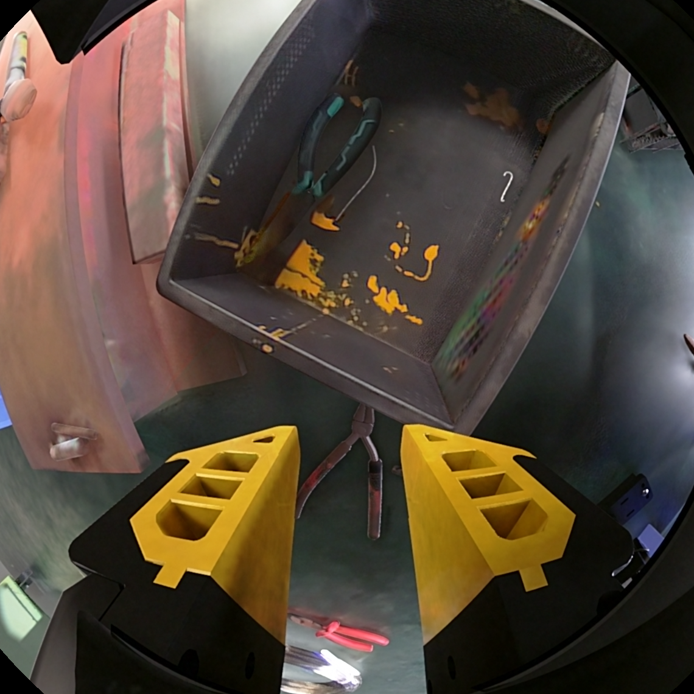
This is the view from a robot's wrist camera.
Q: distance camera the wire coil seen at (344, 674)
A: Roughly 18.4 inches.
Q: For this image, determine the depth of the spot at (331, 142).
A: Roughly 10.5 inches.
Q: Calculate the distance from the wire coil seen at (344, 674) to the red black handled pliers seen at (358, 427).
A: Roughly 27.0 inches.
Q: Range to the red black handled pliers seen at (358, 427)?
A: Roughly 12.9 inches.
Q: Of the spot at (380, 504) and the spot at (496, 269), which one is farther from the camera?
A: The spot at (380, 504).
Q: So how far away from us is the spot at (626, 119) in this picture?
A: Roughly 7.6 inches.
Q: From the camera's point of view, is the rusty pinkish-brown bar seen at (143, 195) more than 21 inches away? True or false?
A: False.
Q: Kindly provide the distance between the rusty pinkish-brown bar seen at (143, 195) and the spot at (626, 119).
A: Roughly 20.9 inches.
